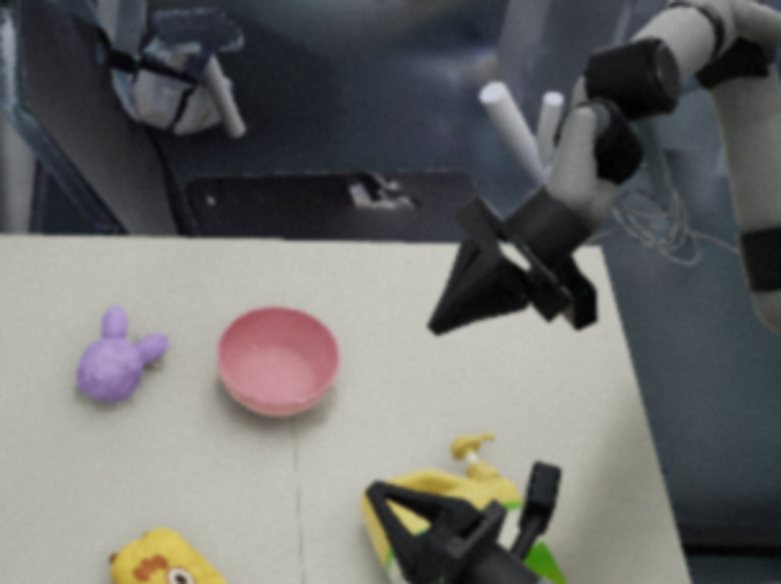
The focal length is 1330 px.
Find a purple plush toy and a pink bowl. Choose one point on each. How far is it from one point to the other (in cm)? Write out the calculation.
Purple plush toy: at (119, 372), depth ≈ 139.7 cm
Pink bowl: at (267, 380), depth ≈ 146.0 cm
Offset in the image plane ≈ 15.3 cm
Depth offset = 146.0 - 139.7 = 6.3 cm
Straight-line distance = √(offset in the image plane² + depth offset²) = √(15.3² + 6.3²) = 16.5 cm
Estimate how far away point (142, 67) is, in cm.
188.9
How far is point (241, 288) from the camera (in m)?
1.549
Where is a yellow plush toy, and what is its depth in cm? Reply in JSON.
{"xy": [154, 575], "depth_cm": 124.6}
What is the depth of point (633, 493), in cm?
141.7
